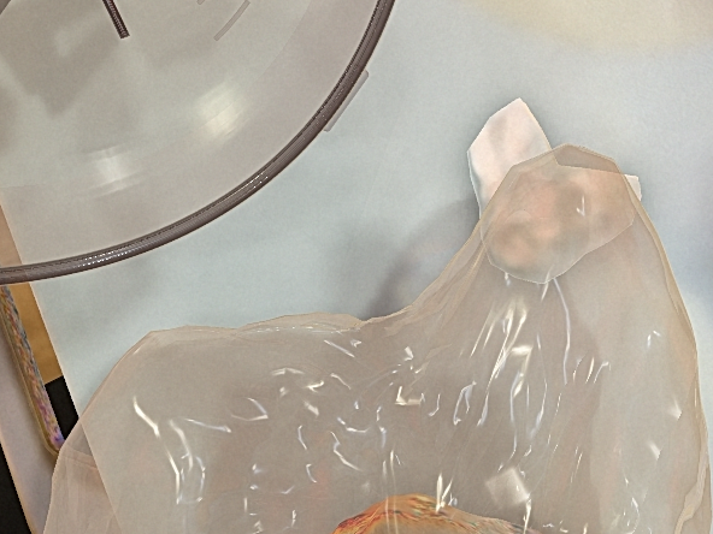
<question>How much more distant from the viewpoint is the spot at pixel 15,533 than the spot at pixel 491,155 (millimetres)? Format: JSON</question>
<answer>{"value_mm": 624}</answer>
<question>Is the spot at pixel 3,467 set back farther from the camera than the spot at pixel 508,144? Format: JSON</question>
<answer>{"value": true}</answer>
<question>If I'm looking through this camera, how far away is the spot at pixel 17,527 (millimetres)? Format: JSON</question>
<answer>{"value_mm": 891}</answer>
